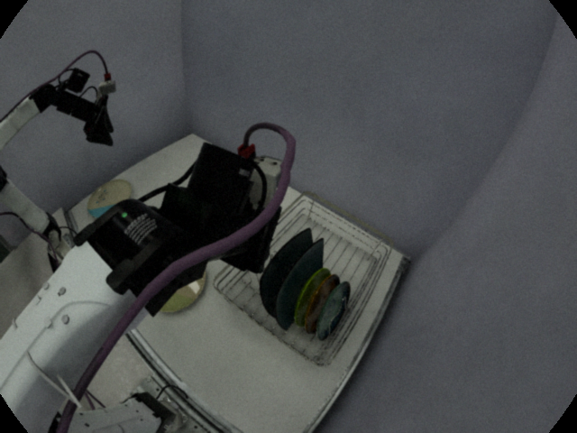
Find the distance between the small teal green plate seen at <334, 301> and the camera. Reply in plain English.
The small teal green plate seen at <334, 301> is at a depth of 52.1 cm.

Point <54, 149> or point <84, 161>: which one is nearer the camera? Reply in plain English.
Of point <54, 149> and point <84, 161>, the one in front from the camera's view is point <54, 149>.

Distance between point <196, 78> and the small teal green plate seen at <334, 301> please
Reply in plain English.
Taking depth into account, point <196, 78> and the small teal green plate seen at <334, 301> are 99.3 cm apart.

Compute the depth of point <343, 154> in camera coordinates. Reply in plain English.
The depth of point <343, 154> is 66.7 cm.

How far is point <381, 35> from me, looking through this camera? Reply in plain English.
The depth of point <381, 35> is 39.5 cm.

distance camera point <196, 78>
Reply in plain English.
Seen from the camera, point <196, 78> lies at a depth of 83.3 cm.

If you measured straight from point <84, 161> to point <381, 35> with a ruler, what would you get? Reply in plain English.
Point <381, 35> lies at a distance from point <84, 161> of about 111.5 cm.

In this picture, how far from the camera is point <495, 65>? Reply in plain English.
Point <495, 65> sits 27.6 cm from the camera.

